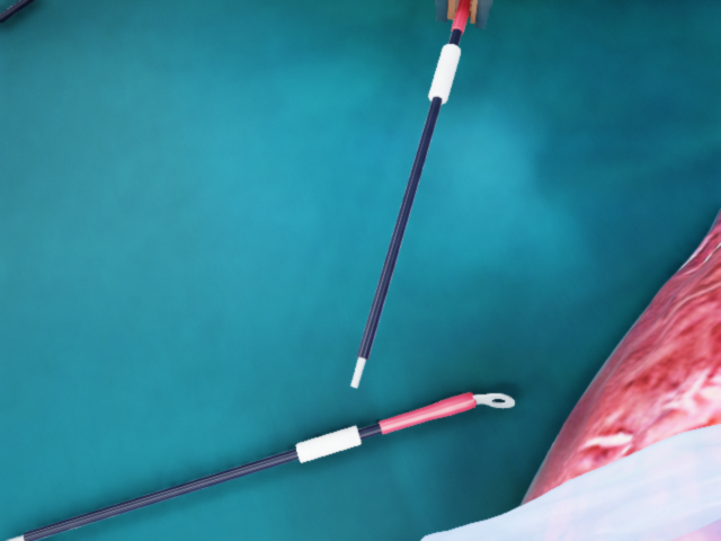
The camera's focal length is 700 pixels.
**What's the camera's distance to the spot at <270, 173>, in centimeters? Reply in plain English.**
The spot at <270, 173> has a depth from the camera of 32.8 centimeters.

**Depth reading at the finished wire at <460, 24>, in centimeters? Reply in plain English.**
The camera sees the finished wire at <460, 24> at a depth of 28.8 centimeters.

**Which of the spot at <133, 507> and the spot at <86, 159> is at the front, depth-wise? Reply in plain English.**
Between the spot at <86, 159> and the spot at <133, 507>, the nearer to the camera turns out to be the spot at <133, 507>.

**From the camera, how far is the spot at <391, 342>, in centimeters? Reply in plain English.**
The range from the camera to the spot at <391, 342> is 29.5 centimeters.

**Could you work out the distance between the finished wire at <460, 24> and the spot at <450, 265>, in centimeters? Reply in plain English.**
The real-world distance between the finished wire at <460, 24> and the spot at <450, 265> is approximately 10.0 centimeters.

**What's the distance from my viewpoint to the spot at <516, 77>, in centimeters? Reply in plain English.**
From where the picture was taken, the spot at <516, 77> is about 34.0 centimeters away.

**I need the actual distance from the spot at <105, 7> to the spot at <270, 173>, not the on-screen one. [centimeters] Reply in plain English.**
As the crow flies, the spot at <105, 7> to the spot at <270, 173> is 13.9 centimeters.

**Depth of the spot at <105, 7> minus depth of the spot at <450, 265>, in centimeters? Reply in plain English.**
The depth gap between the spot at <450, 265> and the farther spot at <105, 7> is 6.6 centimeters.

